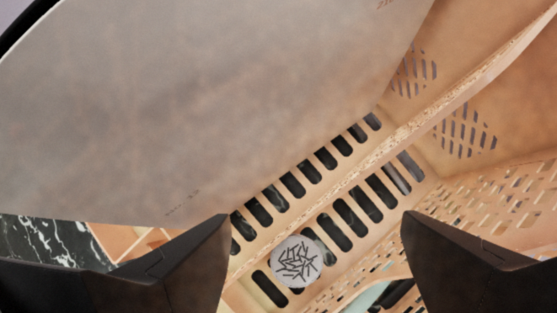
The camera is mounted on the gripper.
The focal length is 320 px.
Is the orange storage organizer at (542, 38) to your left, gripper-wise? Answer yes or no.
No

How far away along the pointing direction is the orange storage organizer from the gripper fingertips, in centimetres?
5.0 centimetres

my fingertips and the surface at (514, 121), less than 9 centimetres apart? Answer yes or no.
No

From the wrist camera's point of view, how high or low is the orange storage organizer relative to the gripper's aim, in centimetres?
Up 8.4 centimetres

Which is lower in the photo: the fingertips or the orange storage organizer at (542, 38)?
The fingertips

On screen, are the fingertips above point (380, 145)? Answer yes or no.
No

